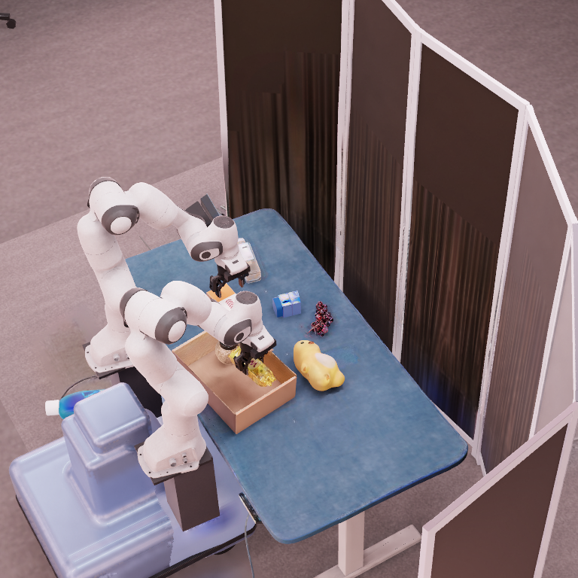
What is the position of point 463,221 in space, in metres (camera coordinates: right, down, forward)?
(0.594, -0.230, 4.081)

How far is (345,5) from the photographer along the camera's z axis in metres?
4.258

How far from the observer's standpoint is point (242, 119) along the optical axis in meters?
4.712

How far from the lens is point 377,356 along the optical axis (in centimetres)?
418.3

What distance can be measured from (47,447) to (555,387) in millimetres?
1973

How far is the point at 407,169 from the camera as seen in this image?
4216mm

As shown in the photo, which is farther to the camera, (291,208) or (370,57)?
(291,208)

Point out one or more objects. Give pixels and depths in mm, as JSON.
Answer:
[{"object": "yellow plush duck", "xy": [323, 369], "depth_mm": 4016}]

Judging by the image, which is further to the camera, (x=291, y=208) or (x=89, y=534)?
(x=291, y=208)

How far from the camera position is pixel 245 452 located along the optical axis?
3.911 m

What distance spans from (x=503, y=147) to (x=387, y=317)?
52.94 inches

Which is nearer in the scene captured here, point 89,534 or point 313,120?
point 89,534

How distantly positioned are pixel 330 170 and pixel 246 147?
34.9 centimetres

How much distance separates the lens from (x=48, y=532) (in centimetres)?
414.2

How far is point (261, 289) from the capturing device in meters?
4.426

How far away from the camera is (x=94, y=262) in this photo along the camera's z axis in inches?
151.71

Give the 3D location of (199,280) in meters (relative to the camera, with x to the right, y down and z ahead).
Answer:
(-0.336, -0.032, 4.468)

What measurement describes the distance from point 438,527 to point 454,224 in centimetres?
177.4
